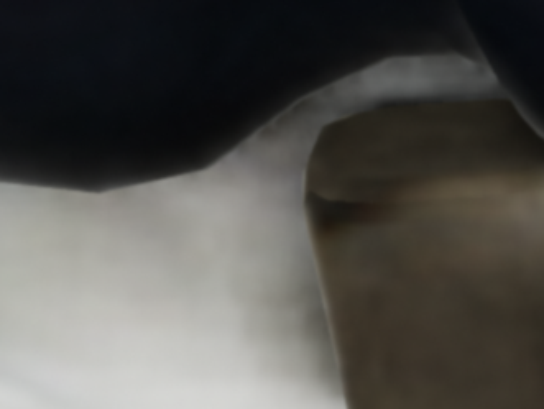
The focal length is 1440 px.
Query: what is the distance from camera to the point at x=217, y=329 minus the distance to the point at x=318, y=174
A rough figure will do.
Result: 2 centimeters.
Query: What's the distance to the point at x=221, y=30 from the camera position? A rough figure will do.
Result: 8 centimeters.
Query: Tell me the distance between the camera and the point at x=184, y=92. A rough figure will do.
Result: 9 centimeters.
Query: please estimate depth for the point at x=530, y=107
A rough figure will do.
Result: 8 centimeters.
